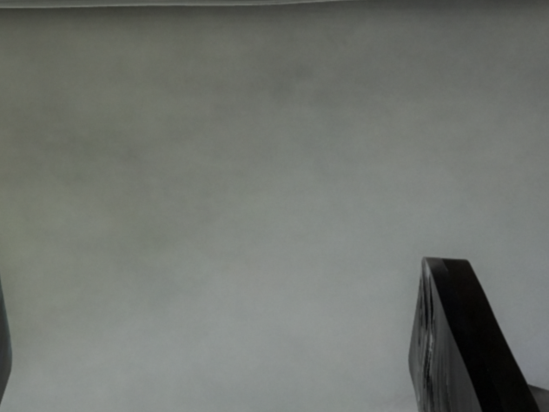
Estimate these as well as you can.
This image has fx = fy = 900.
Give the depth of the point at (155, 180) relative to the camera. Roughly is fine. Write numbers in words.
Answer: Eighteen centimetres.
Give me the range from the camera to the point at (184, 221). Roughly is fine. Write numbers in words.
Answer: Eighteen centimetres.
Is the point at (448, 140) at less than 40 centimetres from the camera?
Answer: Yes.
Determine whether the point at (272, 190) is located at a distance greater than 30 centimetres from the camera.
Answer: No.
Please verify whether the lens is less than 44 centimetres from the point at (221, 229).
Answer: Yes.
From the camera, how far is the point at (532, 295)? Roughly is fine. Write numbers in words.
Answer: Twenty centimetres.
